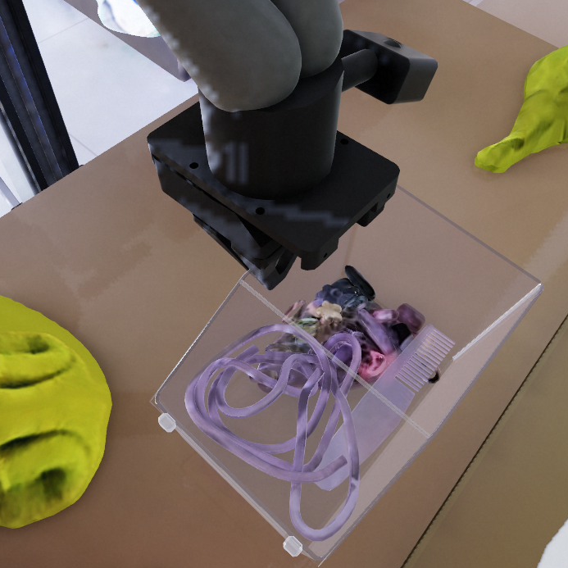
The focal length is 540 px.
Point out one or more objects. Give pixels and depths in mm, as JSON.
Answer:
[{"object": "long black hair clip", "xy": [364, 284], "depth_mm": 405}, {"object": "translucent purple comb", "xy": [384, 381], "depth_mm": 358}, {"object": "cream flower hair clip", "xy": [324, 310], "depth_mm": 379}, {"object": "green cloth", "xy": [556, 103], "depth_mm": 527}, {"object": "lilac hair clip", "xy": [364, 315], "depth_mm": 391}]

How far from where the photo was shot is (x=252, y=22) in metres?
0.173

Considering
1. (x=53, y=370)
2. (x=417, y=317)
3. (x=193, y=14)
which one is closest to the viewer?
(x=193, y=14)

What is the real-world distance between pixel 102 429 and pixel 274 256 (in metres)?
0.188

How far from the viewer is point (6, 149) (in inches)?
36.05

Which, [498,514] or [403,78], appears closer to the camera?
[498,514]

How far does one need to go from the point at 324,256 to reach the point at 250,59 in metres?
0.083

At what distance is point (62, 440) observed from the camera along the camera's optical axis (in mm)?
322

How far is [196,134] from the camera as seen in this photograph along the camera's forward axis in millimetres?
249

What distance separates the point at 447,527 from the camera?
11.74 inches

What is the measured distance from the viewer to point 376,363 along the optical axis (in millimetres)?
373

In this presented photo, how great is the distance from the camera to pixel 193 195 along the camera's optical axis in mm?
251

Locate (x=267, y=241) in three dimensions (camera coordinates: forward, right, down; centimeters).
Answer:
(23.8, -0.7, -1.9)

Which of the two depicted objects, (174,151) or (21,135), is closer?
(174,151)

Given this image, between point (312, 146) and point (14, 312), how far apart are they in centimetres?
26.7

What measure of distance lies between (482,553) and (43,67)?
87.3cm

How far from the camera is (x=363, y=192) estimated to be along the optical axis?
230 millimetres

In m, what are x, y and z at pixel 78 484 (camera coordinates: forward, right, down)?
(0.331, -0.128, 0.124)
